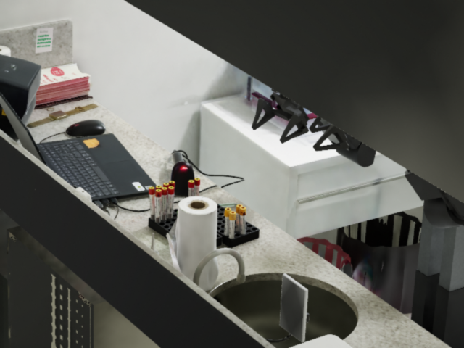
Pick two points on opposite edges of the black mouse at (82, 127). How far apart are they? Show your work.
Actual span ≈ 10.7 cm
Edge pixels: (66, 129), (105, 126)
Span in pixels = √((105 - 66)² + (129 - 126)²) = 39 px
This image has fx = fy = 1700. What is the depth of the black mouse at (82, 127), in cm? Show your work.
Distance from the camera = focal length × actual span / span in pixels = 1700 × 10.7 / 39 = 466.4 cm
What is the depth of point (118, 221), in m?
4.24
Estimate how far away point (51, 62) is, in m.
4.91
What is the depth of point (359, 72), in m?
2.91
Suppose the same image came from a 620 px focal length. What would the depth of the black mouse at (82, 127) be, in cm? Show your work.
Distance from the camera = focal length × actual span / span in pixels = 620 × 10.7 / 39 = 170.1 cm
